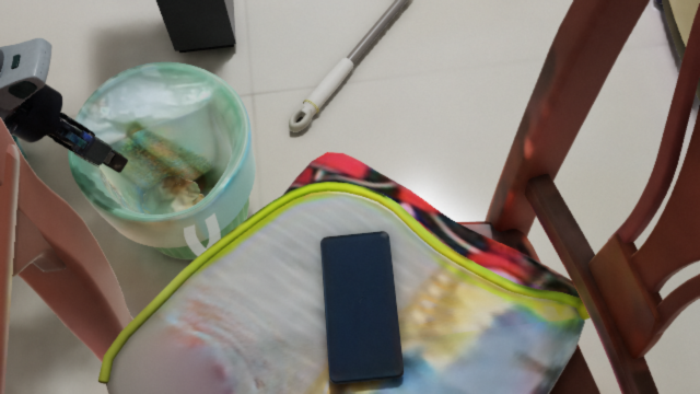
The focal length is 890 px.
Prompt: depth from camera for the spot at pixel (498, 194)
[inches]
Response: 36.3 in

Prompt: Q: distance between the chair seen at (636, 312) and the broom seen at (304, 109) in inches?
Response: 33.9 in

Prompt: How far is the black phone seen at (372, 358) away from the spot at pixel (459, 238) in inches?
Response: 6.5 in

